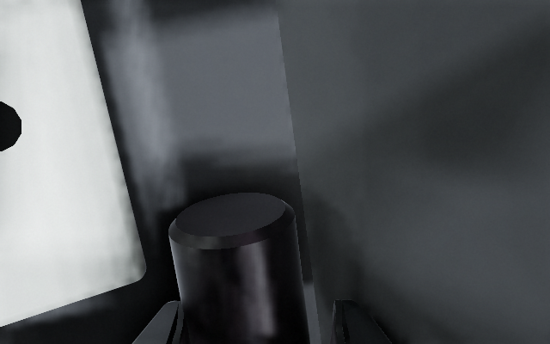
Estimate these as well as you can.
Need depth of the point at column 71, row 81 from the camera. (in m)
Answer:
It's 0.076 meters away.
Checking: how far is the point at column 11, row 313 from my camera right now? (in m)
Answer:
About 0.080 meters from the camera.
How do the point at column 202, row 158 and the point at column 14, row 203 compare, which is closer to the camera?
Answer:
The point at column 14, row 203, I think.
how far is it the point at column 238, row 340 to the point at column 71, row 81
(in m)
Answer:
Approximately 0.040 meters.
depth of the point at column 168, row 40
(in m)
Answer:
0.091 meters from the camera.
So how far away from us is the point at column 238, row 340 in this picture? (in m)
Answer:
Somewhere near 0.088 meters.
